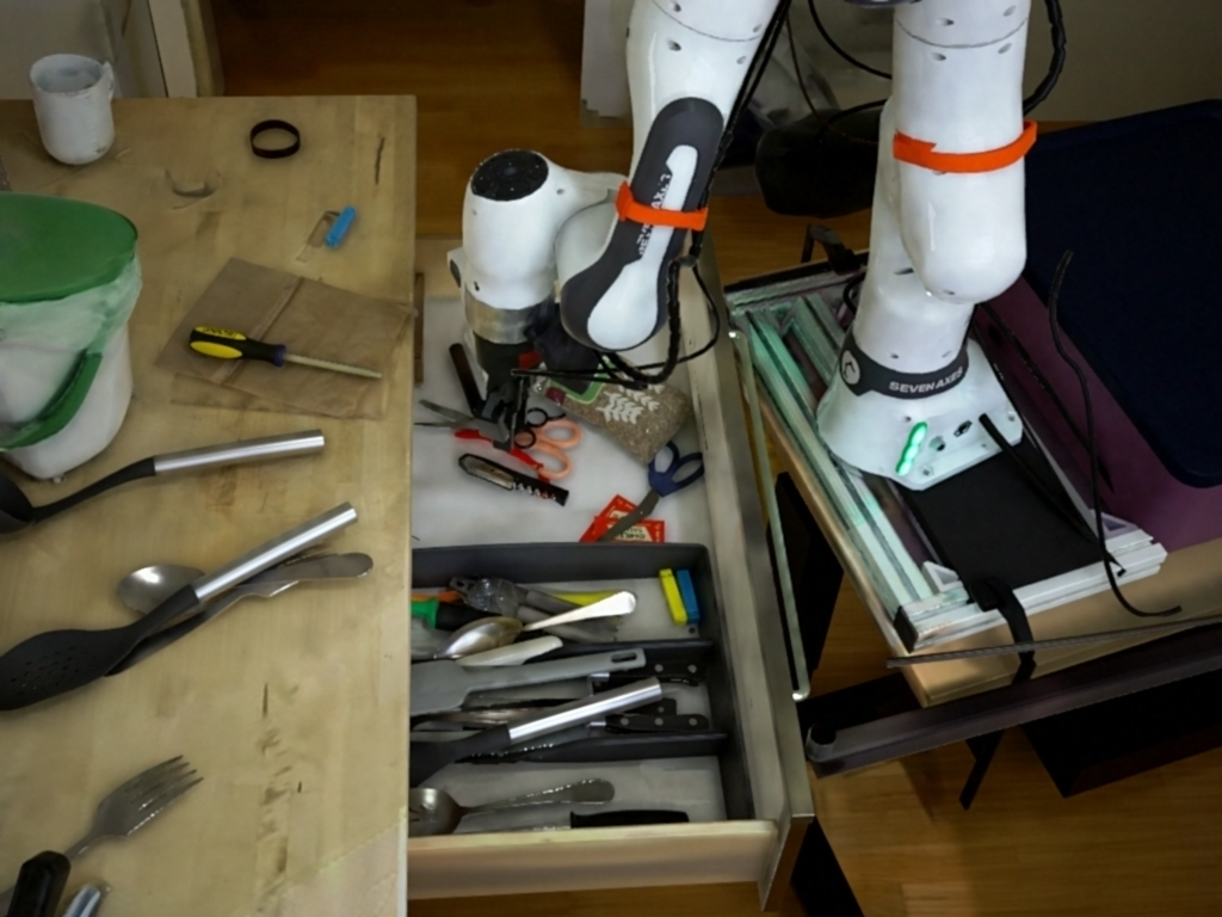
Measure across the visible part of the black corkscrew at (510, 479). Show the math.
Real size: about 13.0 cm
Edges: (458, 458), (566, 501)
Apparent size = sqrt((566 - 458)^2 + (501 - 458)^2) = 116 px
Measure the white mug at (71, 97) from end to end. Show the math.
Real size: about 11.7 cm
Edges: (71, 54), (71, 163)
Apparent size = 163 - 54 = 109 px
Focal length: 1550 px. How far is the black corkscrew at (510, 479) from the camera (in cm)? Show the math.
Depth = focal length * real size / apparent size = 1550 * 13.0 / 116 = 173.7 cm
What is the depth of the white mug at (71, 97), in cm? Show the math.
Depth = focal length * real size / apparent size = 1550 * 11.7 / 109 = 166.4 cm
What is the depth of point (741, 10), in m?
1.215
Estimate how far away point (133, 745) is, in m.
1.269
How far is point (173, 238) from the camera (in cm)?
165.5
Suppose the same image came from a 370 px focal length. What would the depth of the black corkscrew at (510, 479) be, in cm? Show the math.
Depth = focal length * real size / apparent size = 370 * 13.0 / 116 = 41.5 cm
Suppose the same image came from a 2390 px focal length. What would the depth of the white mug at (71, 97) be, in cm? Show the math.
Depth = focal length * real size / apparent size = 2390 * 11.7 / 109 = 256.5 cm
